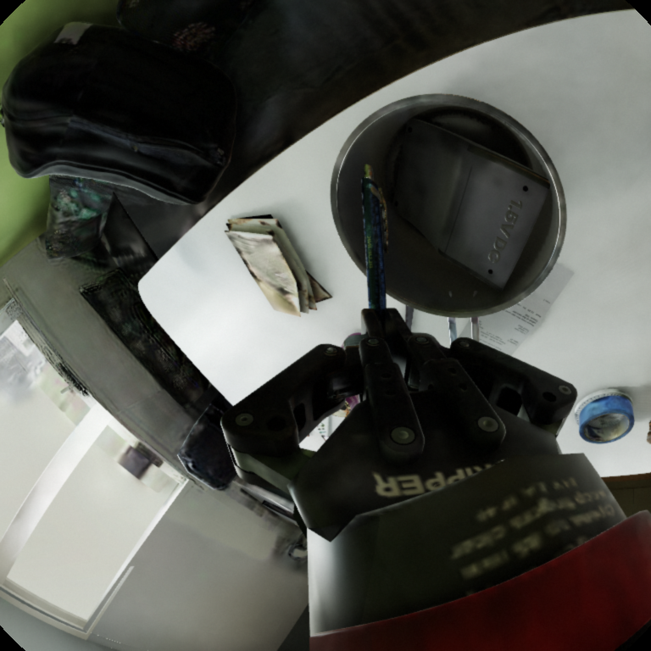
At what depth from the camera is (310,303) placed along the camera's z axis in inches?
17.99

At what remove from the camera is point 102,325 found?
4.256 feet

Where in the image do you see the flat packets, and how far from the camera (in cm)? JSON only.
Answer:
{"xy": [254, 223], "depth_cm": 40.7}

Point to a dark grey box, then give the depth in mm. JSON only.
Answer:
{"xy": [468, 197], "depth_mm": 199}

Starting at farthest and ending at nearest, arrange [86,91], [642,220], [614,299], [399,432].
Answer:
[86,91]
[614,299]
[642,220]
[399,432]

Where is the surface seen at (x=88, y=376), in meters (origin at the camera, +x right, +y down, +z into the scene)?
(-1.207, 0.261, 1.213)

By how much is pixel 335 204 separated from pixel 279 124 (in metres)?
0.421

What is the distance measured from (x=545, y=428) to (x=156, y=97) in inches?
22.50

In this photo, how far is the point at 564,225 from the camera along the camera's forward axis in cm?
14.5

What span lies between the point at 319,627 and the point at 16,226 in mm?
1562

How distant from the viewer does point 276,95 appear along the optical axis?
0.458 metres

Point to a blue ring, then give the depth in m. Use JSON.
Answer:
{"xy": [614, 433], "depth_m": 0.300}

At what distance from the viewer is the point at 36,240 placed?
1.015 meters

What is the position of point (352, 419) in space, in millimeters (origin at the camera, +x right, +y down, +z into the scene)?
(8, 28, 89)

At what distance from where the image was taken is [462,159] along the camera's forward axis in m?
0.189

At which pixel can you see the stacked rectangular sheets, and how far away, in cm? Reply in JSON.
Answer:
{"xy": [281, 291], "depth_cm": 46.0}

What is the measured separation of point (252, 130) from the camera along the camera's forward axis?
1.752ft

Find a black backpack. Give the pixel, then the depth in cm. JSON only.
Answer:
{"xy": [149, 125], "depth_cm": 35.7}

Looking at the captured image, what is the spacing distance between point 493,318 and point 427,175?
195mm

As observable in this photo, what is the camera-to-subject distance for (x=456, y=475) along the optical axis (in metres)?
0.066

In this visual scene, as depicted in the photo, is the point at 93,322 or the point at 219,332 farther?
the point at 93,322

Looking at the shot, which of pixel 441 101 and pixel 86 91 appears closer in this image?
pixel 441 101

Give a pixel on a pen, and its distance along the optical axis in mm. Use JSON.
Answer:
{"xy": [375, 259], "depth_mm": 166}
